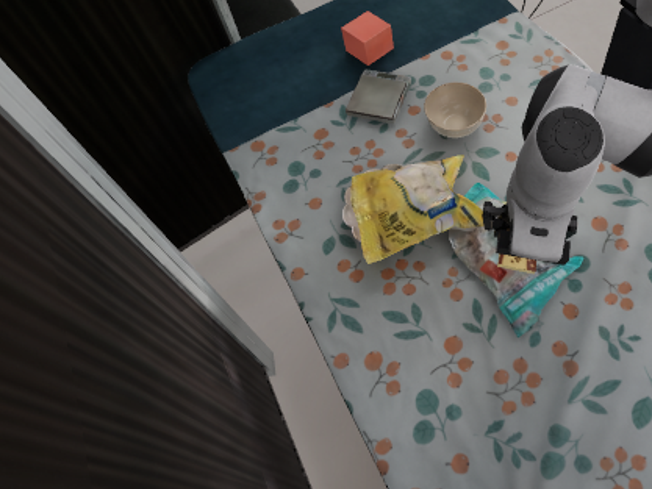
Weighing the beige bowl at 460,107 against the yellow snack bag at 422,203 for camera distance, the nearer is the yellow snack bag.
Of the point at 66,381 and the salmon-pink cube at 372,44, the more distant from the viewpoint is the salmon-pink cube at 372,44.
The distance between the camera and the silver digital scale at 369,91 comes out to 111.1 cm.
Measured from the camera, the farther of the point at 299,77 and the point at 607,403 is the point at 299,77.
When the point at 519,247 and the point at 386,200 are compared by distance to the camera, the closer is the point at 519,247.
